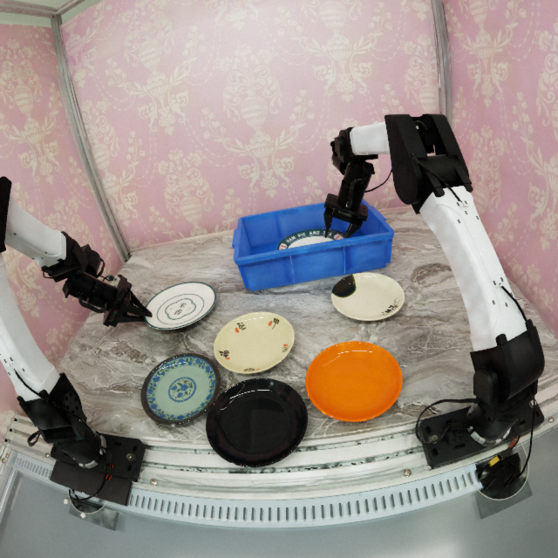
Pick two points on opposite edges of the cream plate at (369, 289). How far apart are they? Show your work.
Physical size ≈ 14.9 cm
Opposite edges: (331, 296), (404, 296)
Size in pixels = 404 - 331 = 73 px
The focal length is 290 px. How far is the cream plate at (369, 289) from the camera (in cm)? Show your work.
Depth = focal length × physical size / size in pixels = 290 × 14.9 / 73 = 59.2 cm
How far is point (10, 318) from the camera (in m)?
0.256
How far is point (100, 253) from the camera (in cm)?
88.5
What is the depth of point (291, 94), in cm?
73.2
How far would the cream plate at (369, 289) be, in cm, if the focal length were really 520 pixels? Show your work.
Depth = focal length × physical size / size in pixels = 520 × 14.9 / 73 = 106.1 cm
